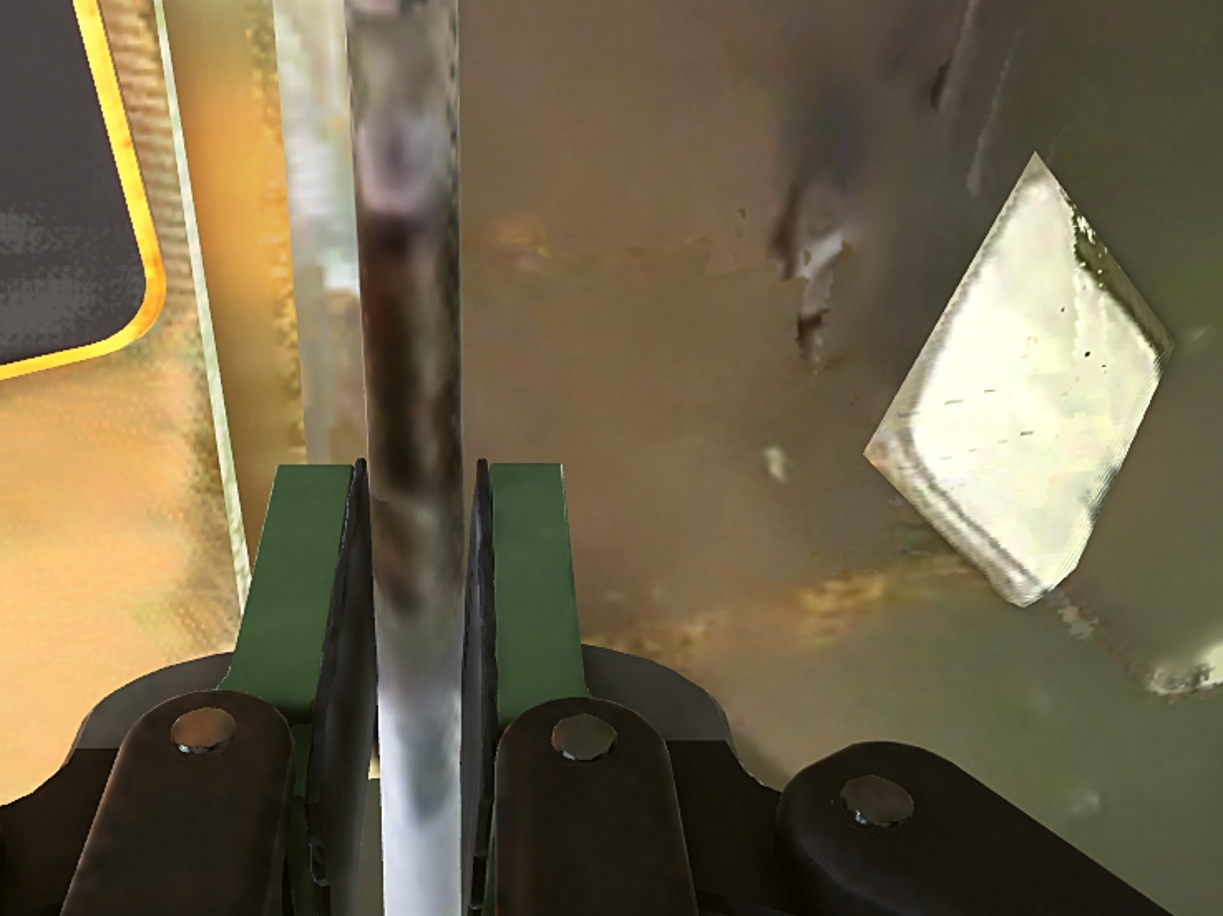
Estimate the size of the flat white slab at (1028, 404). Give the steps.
True size: about 29.4 cm
Edge pixels: (949, 544), (1112, 257)
Size in the image = sqrt((1112 - 949)^2 + (544 - 257)^2) = 330 px
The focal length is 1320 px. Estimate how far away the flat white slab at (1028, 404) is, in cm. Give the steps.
Distance from the camera = focal length * true size / size in the image = 1320 * 29.4 / 330 = 117.6 cm
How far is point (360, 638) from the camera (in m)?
0.118
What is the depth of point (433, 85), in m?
0.103
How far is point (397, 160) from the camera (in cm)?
10.5
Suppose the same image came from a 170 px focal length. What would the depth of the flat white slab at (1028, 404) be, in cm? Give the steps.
Distance from the camera = focal length * true size / size in the image = 170 * 29.4 / 330 = 15.1 cm
